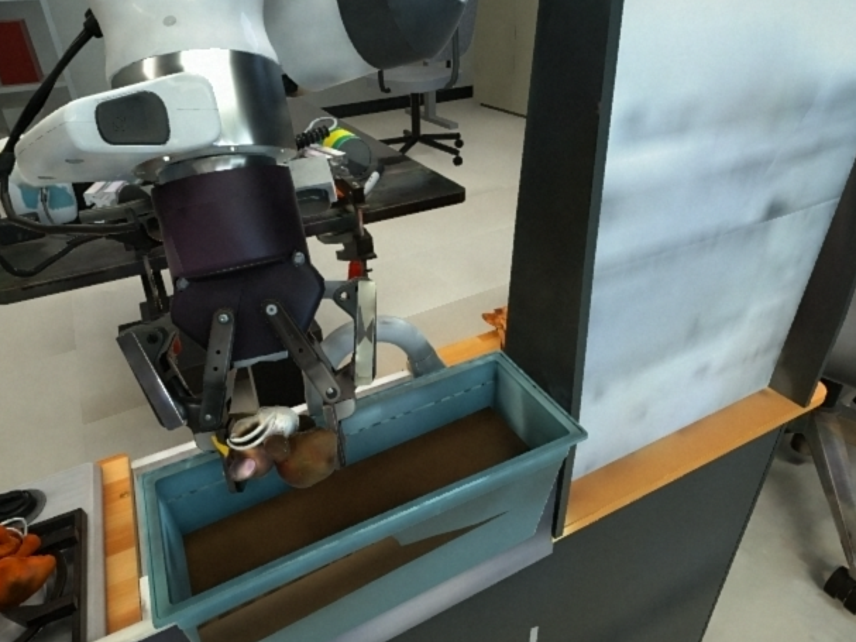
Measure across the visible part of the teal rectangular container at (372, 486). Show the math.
Real size ≈ 26.5 cm
Edge pixels: (150, 601), (548, 395)
Apparent size = √((548 - 150)² + (601 - 395)²) = 448 px
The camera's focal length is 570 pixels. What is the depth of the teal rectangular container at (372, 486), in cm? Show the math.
Depth = focal length × real size / apparent size = 570 × 26.5 / 448 = 33.7 cm
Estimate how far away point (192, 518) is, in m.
0.366
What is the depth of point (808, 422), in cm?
118.5
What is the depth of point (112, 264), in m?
0.653
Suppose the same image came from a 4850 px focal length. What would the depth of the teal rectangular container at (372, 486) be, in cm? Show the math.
Depth = focal length × real size / apparent size = 4850 × 26.5 / 448 = 286.9 cm
